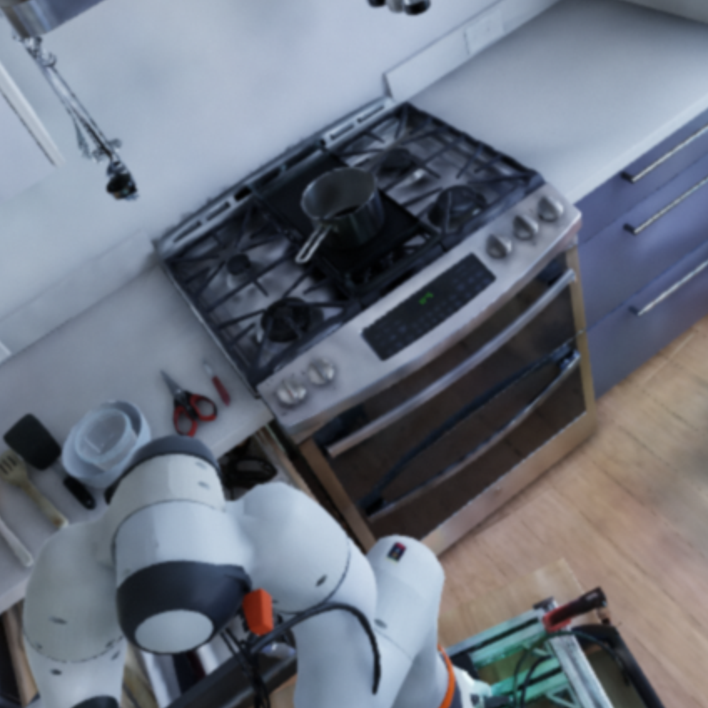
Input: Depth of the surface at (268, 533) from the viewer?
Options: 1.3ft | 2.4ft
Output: 2.4ft
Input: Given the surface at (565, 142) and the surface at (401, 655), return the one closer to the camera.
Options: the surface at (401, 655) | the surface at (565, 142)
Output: the surface at (401, 655)
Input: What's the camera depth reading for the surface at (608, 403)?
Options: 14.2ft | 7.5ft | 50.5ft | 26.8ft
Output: 7.5ft
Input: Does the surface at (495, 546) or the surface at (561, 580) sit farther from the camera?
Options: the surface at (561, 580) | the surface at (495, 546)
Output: the surface at (495, 546)
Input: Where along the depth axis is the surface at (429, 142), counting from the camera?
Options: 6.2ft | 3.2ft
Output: 6.2ft
